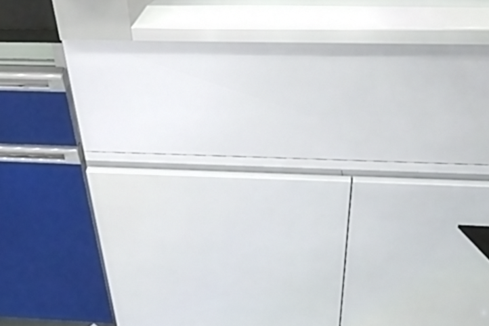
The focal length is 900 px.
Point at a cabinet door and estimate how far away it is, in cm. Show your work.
Location: (272, 245)
Edge pixels: (107, 272), (342, 281)
Size in the image = sqrt((342 - 107)^2 + (281 - 272)^2) = 235 px
True size ≈ 37.2 cm
Depth = focal length * true size / size in the image = 900 * 37.2 / 235 = 142.5 cm
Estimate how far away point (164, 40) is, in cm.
111.0
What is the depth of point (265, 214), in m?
1.297
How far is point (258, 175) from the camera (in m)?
1.251
